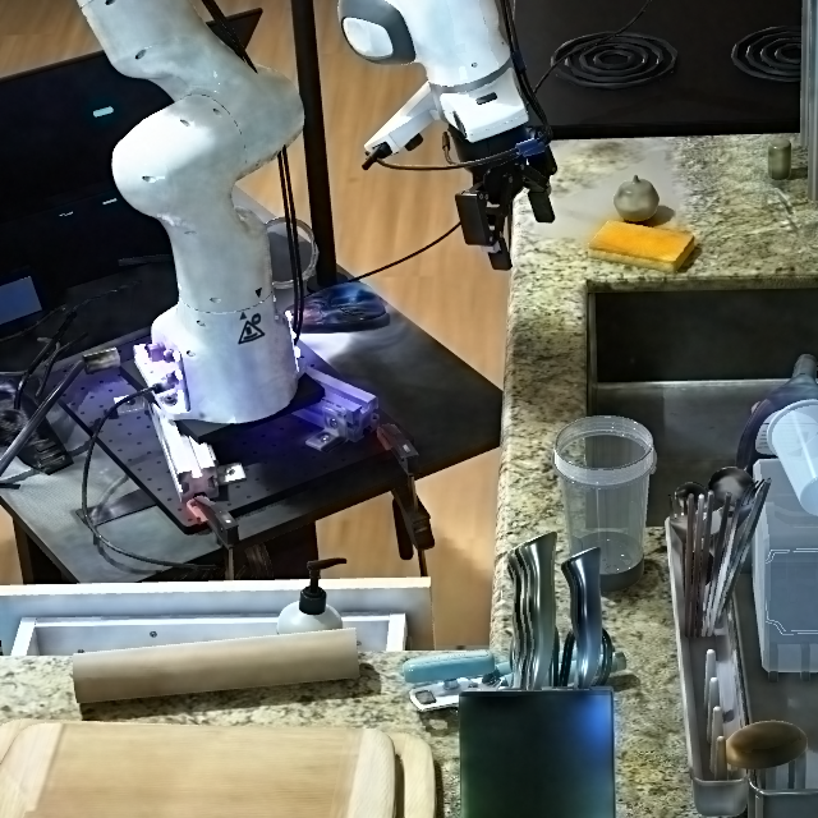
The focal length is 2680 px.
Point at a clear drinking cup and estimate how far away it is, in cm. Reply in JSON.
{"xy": [606, 472], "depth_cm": 260.7}
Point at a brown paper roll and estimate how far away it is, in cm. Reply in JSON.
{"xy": [225, 667], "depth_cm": 257.9}
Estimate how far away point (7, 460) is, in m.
3.14
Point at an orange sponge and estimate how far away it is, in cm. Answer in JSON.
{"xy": [639, 252], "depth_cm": 324.9}
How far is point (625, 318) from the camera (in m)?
3.27
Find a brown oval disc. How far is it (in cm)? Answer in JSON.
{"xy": [772, 741], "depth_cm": 231.5}
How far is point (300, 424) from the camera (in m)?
3.20
